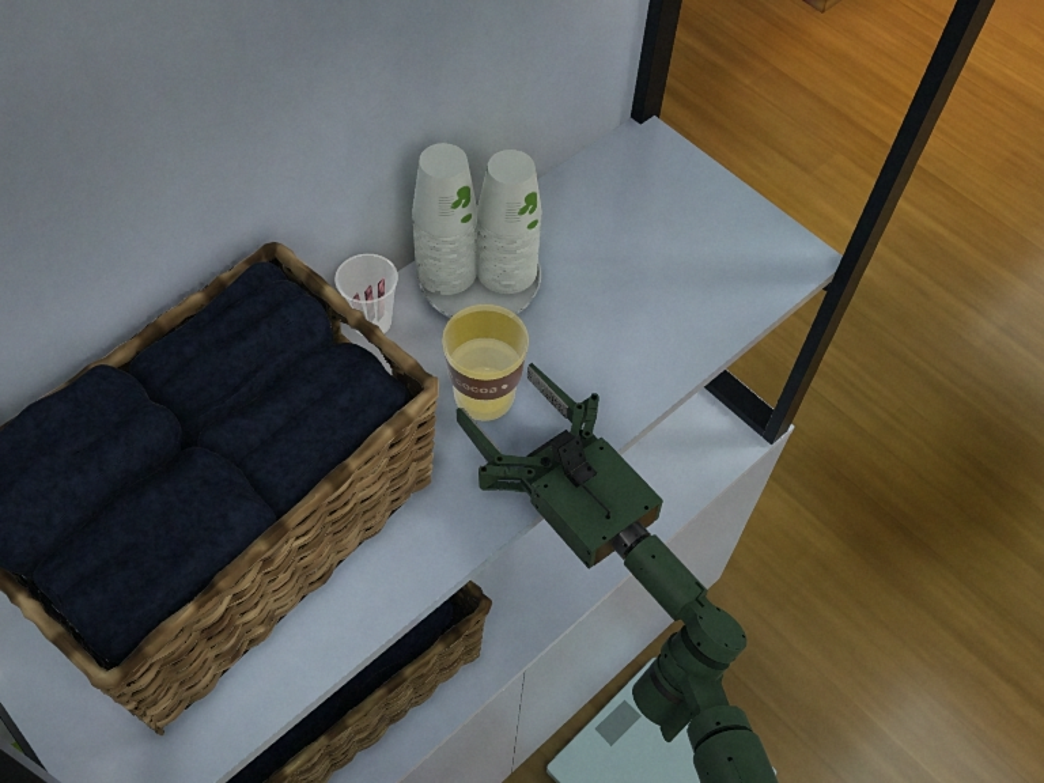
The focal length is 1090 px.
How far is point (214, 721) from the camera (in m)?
1.01
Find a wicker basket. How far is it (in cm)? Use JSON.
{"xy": [447, 653], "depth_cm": 130.7}
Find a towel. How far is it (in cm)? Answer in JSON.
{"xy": [223, 335], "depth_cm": 100.7}
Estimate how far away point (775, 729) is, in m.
2.02
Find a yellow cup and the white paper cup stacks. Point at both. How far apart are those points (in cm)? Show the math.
Yellow cup: pixel (485, 344), depth: about 118.1 cm
White paper cup stacks: pixel (446, 192), depth: about 114.1 cm
Difference across the image: about 16.2 cm
Depth difference = 118.1 - 114.1 = 4.0 cm
Total distance = sqrt(difference across the image^2 + depth difference^2) = sqrt(16.2^2 + 4.0^2) = 16.7 cm
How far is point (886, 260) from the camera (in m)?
2.64
